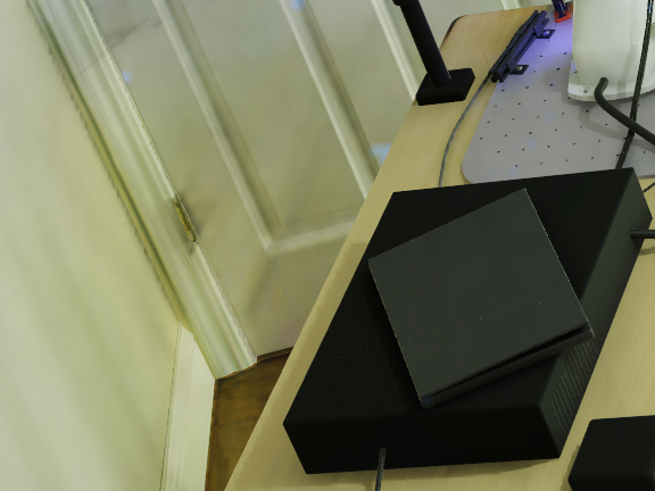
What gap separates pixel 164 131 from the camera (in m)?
6.012

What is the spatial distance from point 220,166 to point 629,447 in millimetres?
1927

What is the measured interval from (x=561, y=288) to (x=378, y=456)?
12.31 inches

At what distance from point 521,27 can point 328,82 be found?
82.2 cm

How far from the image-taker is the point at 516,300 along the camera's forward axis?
174.33 inches

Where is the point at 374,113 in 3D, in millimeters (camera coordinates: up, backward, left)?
(225, -5978, -80)

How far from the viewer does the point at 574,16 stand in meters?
4.962

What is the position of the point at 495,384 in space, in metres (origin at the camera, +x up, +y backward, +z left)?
(-0.172, -4.351, -0.207)

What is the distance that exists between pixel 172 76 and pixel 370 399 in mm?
1632

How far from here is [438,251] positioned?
458.4 centimetres

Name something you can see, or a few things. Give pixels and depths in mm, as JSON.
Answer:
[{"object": "laptop", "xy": [434, 292], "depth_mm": 4513}]

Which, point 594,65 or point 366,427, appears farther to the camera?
point 594,65

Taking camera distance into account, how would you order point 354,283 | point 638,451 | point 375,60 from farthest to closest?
point 375,60 > point 354,283 > point 638,451

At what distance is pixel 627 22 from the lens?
4.907 metres

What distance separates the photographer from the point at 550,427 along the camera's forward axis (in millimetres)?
4315

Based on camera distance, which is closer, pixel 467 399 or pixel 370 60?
pixel 467 399

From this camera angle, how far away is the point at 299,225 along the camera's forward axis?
20.099ft

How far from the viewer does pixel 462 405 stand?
4.341 meters
